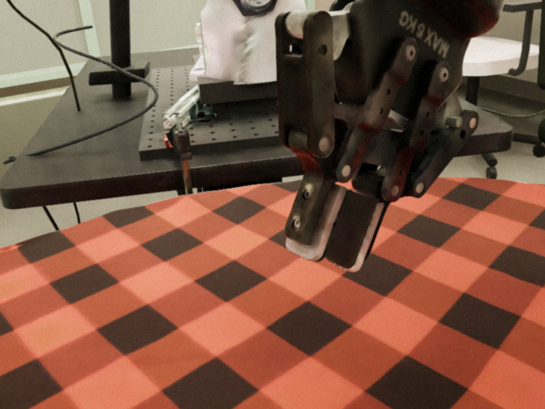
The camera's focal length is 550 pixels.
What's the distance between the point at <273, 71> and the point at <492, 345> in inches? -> The actual distance between the point at <273, 71> and the point at <492, 345> is close to 18.3 inches.
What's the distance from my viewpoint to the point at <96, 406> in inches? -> The scene depth at the point at <96, 406> is 12.2 inches.
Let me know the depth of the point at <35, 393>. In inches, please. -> Seen from the camera, the point at <35, 393> lies at a depth of 12.7 inches.
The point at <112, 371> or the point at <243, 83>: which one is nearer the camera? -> Comparing how far the point at <112, 371> and the point at <243, 83> are from the camera, the nearer is the point at <112, 371>.
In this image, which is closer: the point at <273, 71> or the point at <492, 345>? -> Of the point at <273, 71> and the point at <492, 345>, the lower depth value goes to the point at <492, 345>.
